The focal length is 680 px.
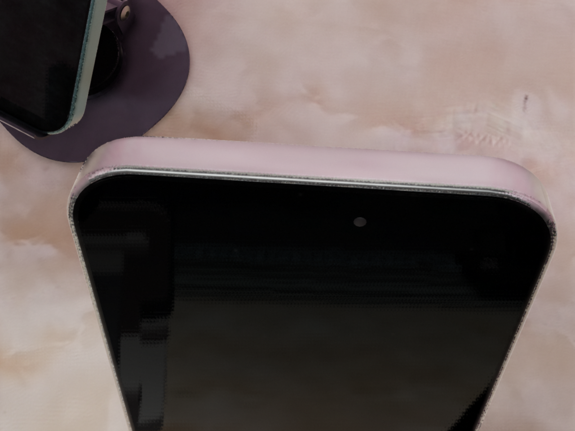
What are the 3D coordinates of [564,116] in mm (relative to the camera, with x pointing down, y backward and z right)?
(-40, -278, 113)

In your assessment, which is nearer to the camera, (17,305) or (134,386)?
(134,386)

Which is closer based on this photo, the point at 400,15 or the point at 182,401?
the point at 182,401

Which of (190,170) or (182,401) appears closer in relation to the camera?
(190,170)

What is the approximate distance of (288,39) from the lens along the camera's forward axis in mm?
290

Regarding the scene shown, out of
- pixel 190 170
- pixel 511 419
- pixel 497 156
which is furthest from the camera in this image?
pixel 497 156

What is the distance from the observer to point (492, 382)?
121 millimetres

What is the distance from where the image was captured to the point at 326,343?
117mm

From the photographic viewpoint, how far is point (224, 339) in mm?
118

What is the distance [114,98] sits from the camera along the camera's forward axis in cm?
28.2

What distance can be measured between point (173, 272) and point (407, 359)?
0.142 feet

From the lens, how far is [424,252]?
0.327 feet

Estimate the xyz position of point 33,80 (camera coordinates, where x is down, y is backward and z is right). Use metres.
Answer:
(-0.043, -0.219, -0.082)

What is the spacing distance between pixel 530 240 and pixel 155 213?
53 millimetres

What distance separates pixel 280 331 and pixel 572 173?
196mm

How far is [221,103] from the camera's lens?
28.2cm

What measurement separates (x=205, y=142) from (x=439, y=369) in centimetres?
5.8

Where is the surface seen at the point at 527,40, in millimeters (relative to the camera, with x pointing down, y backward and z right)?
(-74, -288, 101)

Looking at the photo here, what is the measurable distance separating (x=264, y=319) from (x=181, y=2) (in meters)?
0.217

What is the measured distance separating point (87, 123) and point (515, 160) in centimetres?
17.4

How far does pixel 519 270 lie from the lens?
0.331ft

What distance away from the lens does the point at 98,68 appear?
0.279m

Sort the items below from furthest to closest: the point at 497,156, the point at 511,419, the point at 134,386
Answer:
1. the point at 497,156
2. the point at 511,419
3. the point at 134,386
